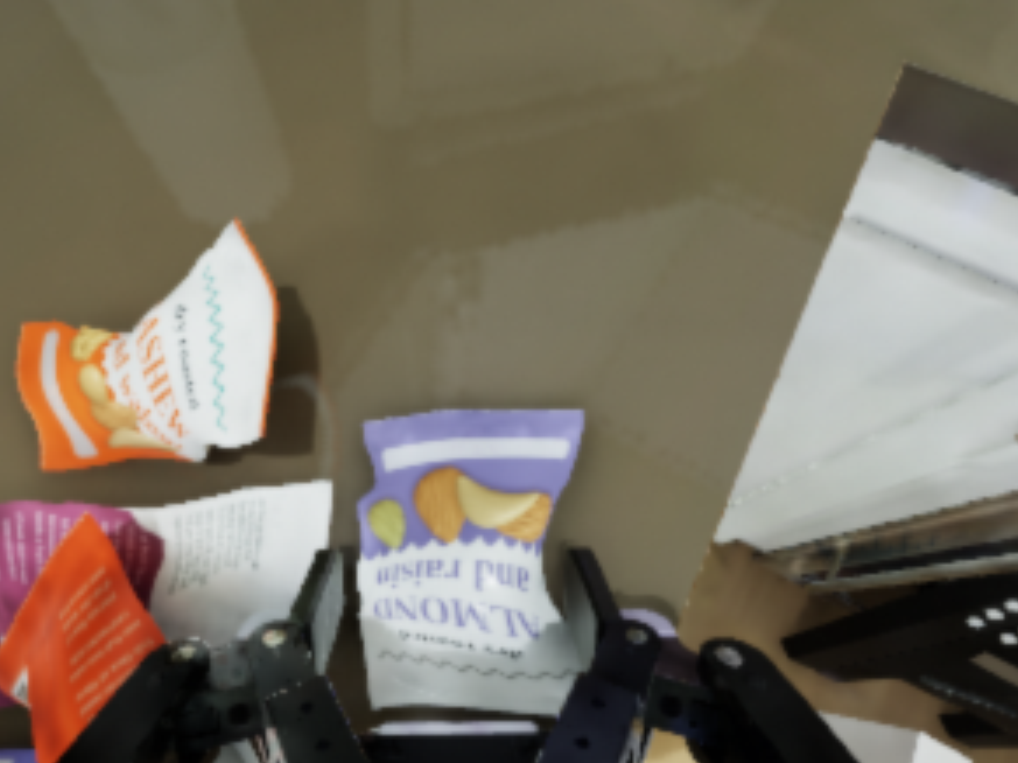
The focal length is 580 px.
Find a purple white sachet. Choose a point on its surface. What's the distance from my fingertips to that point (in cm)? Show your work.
Where the fingertips would meet: at (453, 568), depth: about 18.5 cm
Purple white sachet: at (474, 484), depth: about 18.4 cm
Ahead = object depth - fingertip depth = 18.4 - 18.5 = -0.1 cm
Right of the fingertips: about 0.7 cm
Down from the fingertips: about -2.5 cm
Straight-line distance = sqrt(ahead^2 + right^2 + down^2) = sqrt((-0.1)^2 + 0.7^2 + (-2.5)^2) = 2.6 cm
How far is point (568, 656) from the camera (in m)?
0.166
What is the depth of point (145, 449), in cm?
19.4
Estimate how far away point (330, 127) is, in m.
0.269
